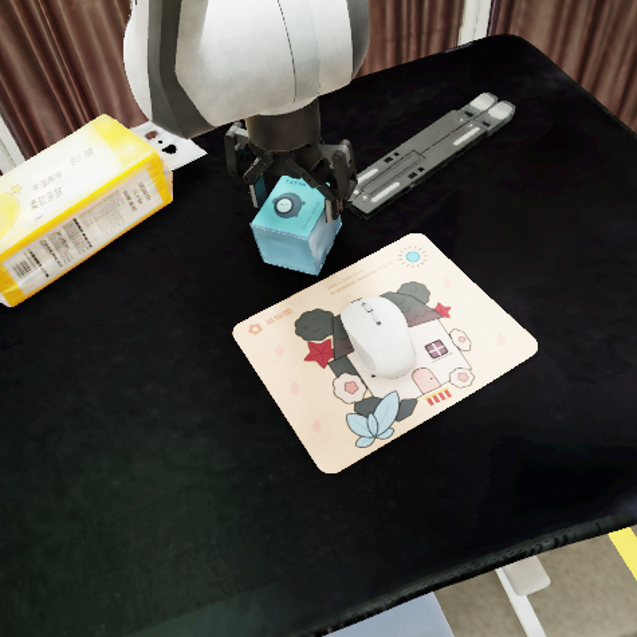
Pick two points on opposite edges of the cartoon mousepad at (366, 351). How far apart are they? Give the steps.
True span ≈ 25.8 cm
Opposite edges: (277, 404), (477, 286)
Apparent span = sqrt((477 - 277)^2 + (404 - 286)^2) = 232 px
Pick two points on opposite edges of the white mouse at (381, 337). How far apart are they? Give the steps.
True span ≈ 6.0 cm
Opposite edges: (354, 349), (407, 326)
Apparent span = sqrt((407 - 354)^2 + (349 - 326)^2) = 58 px
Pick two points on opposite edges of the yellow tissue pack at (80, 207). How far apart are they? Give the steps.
True span ≈ 15.0 cm
Opposite edges: (43, 151), (105, 245)
Apparent span = sqrt((105 - 43)^2 + (245 - 151)^2) = 113 px
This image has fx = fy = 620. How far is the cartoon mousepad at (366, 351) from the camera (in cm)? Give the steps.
Distance from the camera = focal length * true span / apparent span = 620 * 25.8 / 232 = 68.9 cm
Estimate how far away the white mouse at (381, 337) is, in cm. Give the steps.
Distance from the camera = focal length * true span / apparent span = 620 * 6.0 / 58 = 64.1 cm
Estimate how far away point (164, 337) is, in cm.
71.2
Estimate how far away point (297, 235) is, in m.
0.69
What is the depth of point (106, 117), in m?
0.84
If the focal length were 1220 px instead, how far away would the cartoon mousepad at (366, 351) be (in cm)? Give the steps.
Distance from the camera = focal length * true span / apparent span = 1220 * 25.8 / 232 = 135.7 cm
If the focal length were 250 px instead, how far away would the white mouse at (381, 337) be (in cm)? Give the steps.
Distance from the camera = focal length * true span / apparent span = 250 * 6.0 / 58 = 25.9 cm
